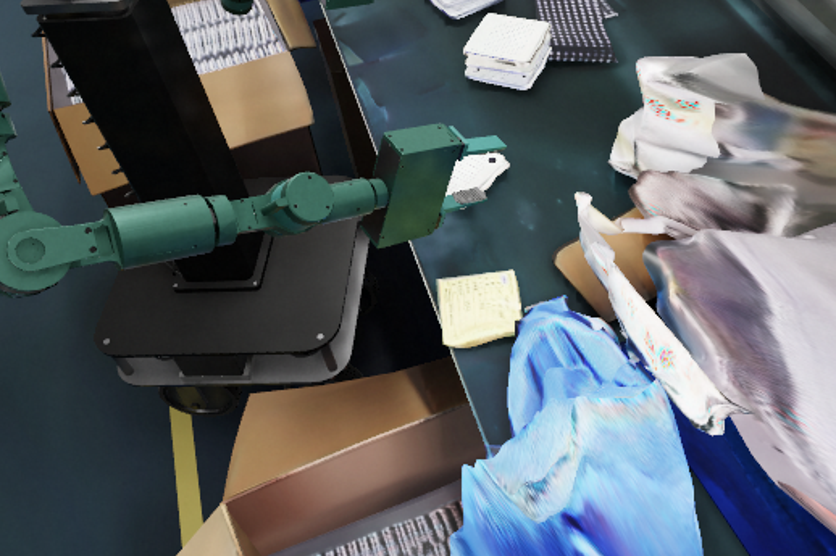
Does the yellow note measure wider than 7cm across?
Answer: yes
